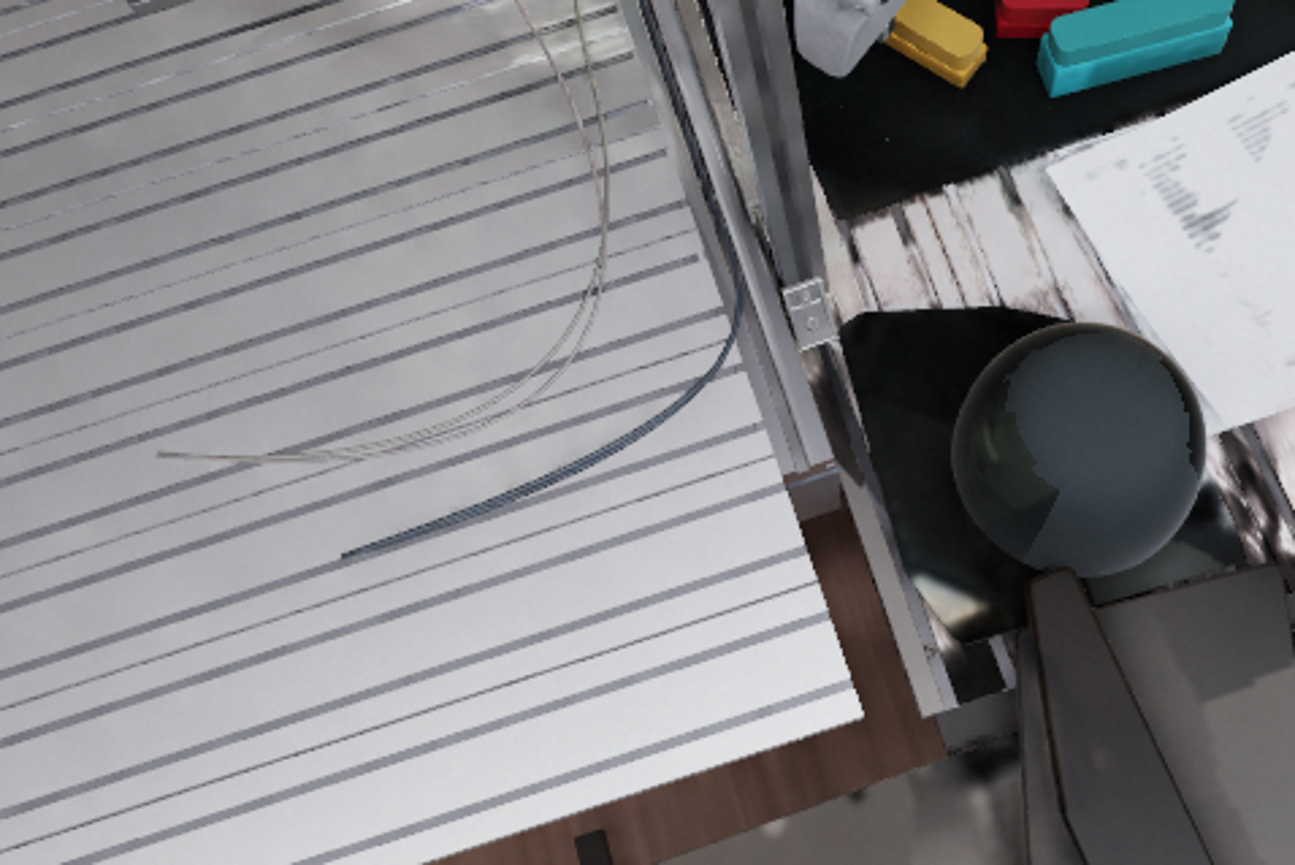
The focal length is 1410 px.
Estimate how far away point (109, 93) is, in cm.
100.9
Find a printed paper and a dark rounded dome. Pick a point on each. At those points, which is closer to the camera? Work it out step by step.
Printed paper: pixel (1215, 172), depth ≈ 97.2 cm
Dark rounded dome: pixel (998, 448), depth ≈ 81.8 cm
Depths: 81.8 < 97.2
Closer: dark rounded dome
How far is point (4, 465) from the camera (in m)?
0.909
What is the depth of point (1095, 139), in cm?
99.2
